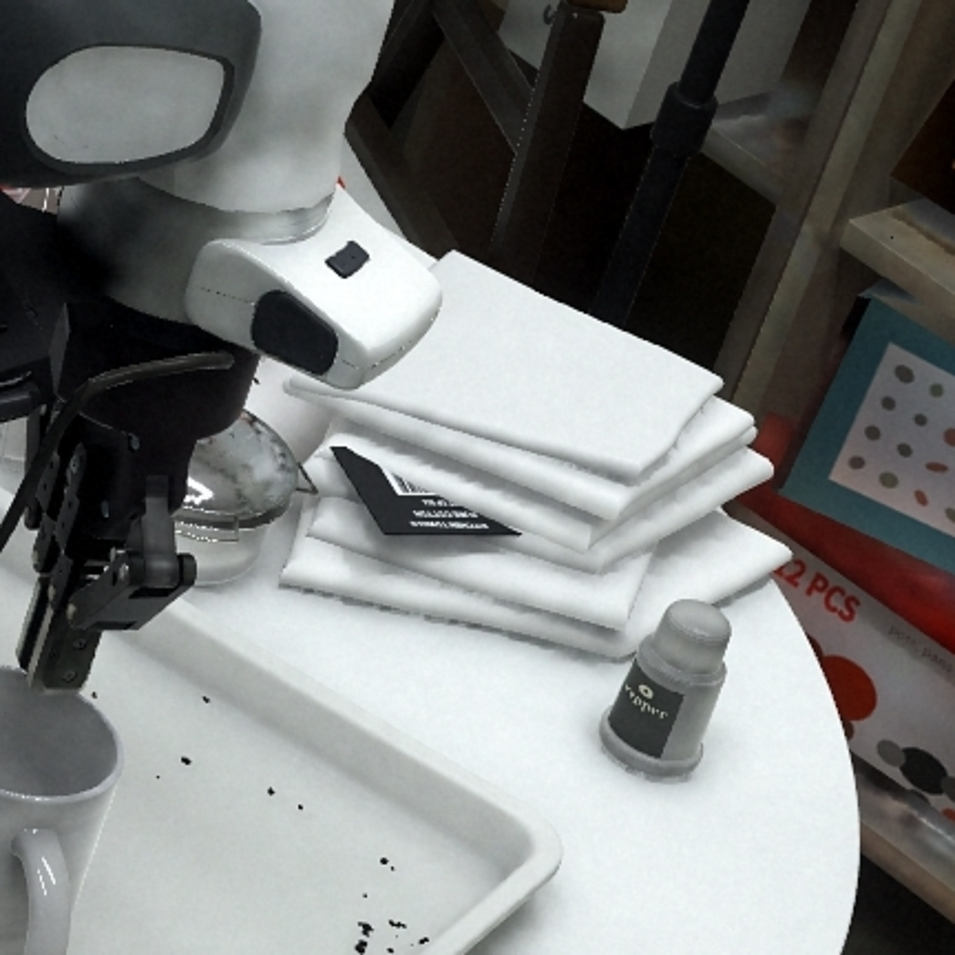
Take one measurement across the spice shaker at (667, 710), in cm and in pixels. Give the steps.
Physical size ≈ 3.9 cm
Edges: (619, 691), (706, 727)
Size in the image = √((706 - 619)² + (727 - 691)²) = 94 px
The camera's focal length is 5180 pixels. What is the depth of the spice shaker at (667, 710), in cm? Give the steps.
Distance = focal length · physical size / size in the image = 5180 · 3.9 / 94 = 214.9 cm
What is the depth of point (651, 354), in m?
2.300
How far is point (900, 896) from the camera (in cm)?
348.5
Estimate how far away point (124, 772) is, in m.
2.026
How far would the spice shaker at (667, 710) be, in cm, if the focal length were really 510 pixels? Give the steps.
Distance = focal length · physical size / size in the image = 510 · 3.9 / 94 = 21.2 cm
